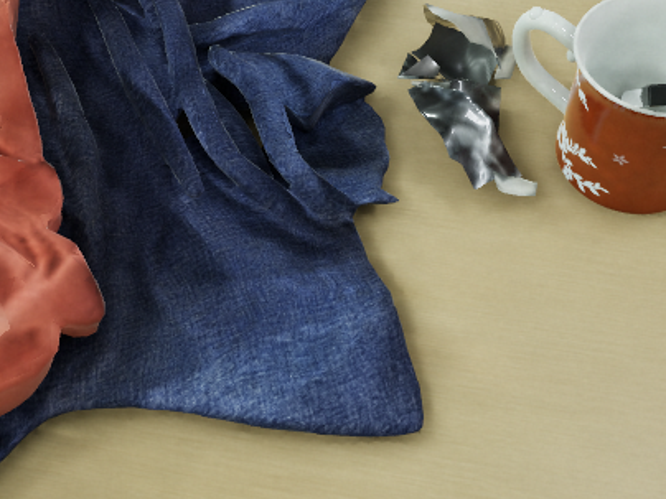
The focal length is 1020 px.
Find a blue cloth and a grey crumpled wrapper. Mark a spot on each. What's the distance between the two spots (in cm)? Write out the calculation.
Blue cloth: at (223, 331), depth ≈ 52.6 cm
Grey crumpled wrapper: at (454, 107), depth ≈ 59.3 cm
Gap across the image ≈ 16.9 cm
Depth gap = 59.3 - 52.6 = 6.7 cm
Distance = √(gap across the image² + depth gap²) = √(16.9² + 6.7²) = 18.2 cm
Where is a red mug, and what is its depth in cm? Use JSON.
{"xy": [600, 130], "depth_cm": 55.5}
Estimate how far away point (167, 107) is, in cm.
58.2
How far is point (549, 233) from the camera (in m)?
0.58
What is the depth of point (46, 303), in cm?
47.9
